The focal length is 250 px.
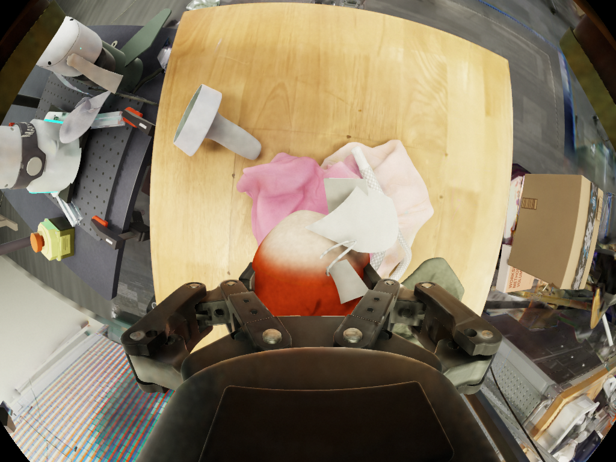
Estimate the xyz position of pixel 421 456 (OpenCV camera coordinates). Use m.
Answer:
(0.010, 0.020, 0.014)

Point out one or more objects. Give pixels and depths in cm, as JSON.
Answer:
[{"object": "controller", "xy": [201, 107], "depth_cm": 22.4}, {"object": "emergency stop button", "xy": [57, 233], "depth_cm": 35.5}, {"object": "taped cardboard box", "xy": [548, 242], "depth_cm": 50.2}]

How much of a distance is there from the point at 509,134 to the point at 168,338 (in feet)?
1.66

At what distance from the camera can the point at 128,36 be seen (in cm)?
32.7

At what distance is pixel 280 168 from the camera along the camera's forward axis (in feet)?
0.78

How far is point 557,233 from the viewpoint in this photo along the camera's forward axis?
1.529ft

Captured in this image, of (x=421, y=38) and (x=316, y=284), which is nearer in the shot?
(x=316, y=284)

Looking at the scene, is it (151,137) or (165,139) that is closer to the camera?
(165,139)

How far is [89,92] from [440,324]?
0.68 m

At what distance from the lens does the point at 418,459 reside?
1.4cm

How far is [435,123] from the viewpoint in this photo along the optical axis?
312mm

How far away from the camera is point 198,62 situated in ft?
0.97

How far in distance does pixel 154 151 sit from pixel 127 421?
1288 mm

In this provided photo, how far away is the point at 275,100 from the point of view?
311mm

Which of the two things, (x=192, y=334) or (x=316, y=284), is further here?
(x=316, y=284)

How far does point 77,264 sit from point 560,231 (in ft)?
4.28

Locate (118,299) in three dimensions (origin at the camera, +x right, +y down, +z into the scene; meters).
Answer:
(-1.338, 0.486, 1.355)

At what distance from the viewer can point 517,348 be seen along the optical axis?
726 millimetres
